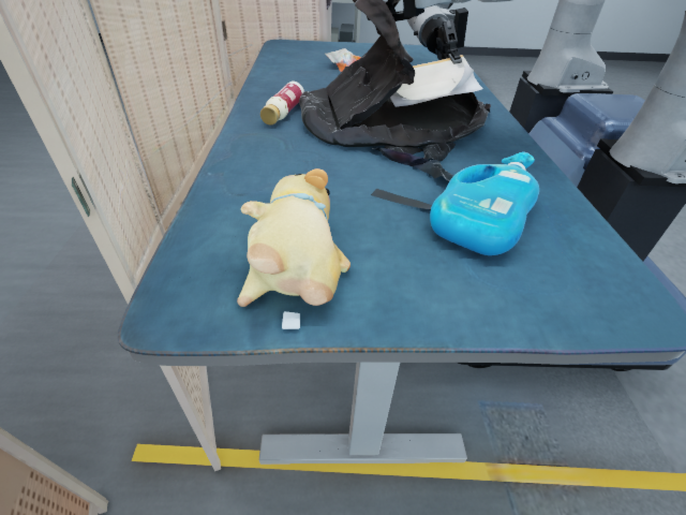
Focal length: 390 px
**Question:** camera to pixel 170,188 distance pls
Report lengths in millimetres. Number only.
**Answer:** 1027

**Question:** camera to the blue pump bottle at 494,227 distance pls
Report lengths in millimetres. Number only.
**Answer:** 543

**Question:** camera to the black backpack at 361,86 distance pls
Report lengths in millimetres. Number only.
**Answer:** 910

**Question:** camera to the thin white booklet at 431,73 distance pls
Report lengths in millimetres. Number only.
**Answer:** 944

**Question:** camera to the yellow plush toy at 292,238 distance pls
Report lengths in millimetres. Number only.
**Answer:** 440

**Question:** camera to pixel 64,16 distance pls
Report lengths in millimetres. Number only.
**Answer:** 561

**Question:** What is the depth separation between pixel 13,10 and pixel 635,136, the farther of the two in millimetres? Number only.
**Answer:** 381

